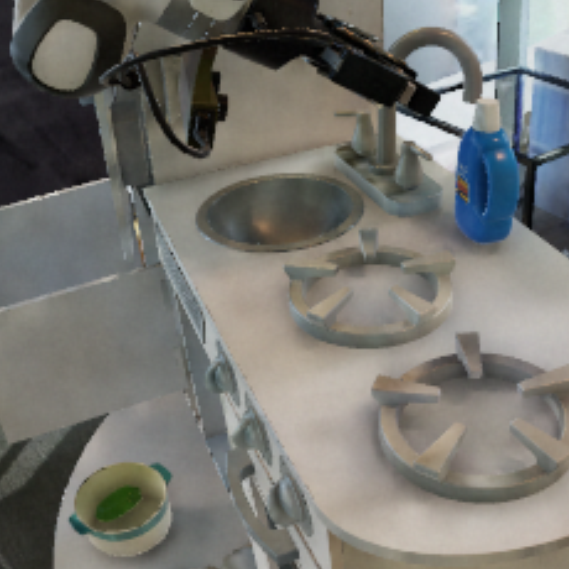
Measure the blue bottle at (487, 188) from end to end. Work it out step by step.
Actual span ≈ 9.8 cm
Edges: (487, 133), (487, 244)
Span in pixels = 244 - 133 = 111 px
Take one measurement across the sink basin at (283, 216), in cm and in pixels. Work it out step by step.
Actual span ≈ 16.5 cm
Edges: (195, 212), (363, 212)
Span in pixels = 363 - 195 = 168 px
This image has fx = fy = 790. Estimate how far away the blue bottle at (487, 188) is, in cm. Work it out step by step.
Depth = focal length × actual span / span in pixels = 790 × 9.8 / 111 = 69.7 cm
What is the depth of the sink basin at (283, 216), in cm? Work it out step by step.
Depth = focal length × actual span / span in pixels = 790 × 16.5 / 168 = 77.6 cm
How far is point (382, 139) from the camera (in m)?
0.779
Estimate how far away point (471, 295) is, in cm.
63.6
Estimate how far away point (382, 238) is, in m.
0.716
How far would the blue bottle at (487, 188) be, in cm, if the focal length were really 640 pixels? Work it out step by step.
Depth = focal length × actual span / span in pixels = 640 × 9.8 / 111 = 56.5 cm
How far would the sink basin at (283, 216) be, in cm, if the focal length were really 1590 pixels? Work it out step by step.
Depth = focal length × actual span / span in pixels = 1590 × 16.5 / 168 = 156.2 cm
